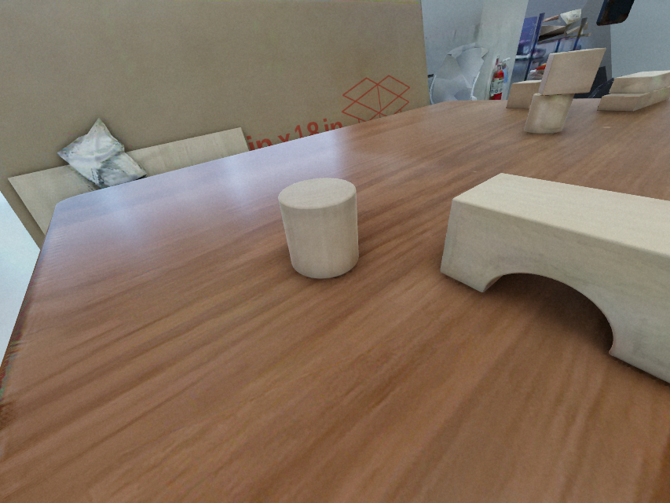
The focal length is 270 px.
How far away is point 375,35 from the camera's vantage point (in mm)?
421

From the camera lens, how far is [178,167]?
289 millimetres

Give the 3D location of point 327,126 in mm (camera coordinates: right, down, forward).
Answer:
(-14, -187, 400)

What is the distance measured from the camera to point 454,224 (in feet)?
0.284

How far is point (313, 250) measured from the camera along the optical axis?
95 millimetres

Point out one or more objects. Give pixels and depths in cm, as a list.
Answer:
- wooden slanted block (623,102): 29.3 cm
- wooden arch (578,238): 6.4 cm
- wooden cylinder (320,207): 8.6 cm

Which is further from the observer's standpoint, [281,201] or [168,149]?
[168,149]

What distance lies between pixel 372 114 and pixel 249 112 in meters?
0.212

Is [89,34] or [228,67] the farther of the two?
[228,67]

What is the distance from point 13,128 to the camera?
0.705 feet

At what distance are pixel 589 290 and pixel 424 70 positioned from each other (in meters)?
0.556

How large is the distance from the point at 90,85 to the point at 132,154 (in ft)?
0.216

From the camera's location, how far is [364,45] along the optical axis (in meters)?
0.412

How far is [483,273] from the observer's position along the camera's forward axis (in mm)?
86

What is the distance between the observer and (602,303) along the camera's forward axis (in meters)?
0.066

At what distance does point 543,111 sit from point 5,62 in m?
0.455

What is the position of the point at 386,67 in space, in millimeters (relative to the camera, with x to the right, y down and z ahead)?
(83, -302, 446)
